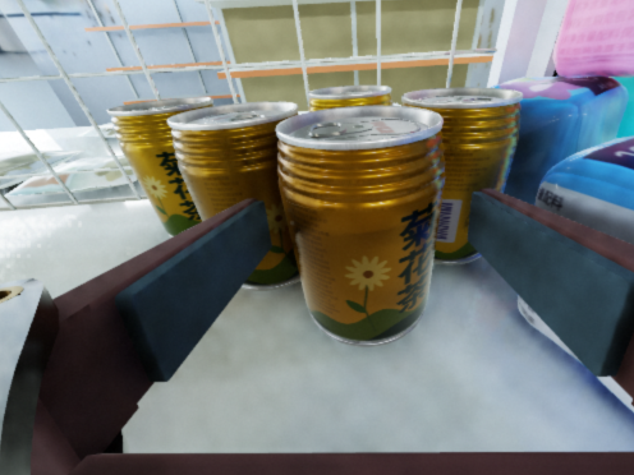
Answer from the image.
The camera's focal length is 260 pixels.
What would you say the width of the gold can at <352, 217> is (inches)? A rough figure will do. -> Maybe 2 inches.
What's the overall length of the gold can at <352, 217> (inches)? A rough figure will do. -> About 4 inches.
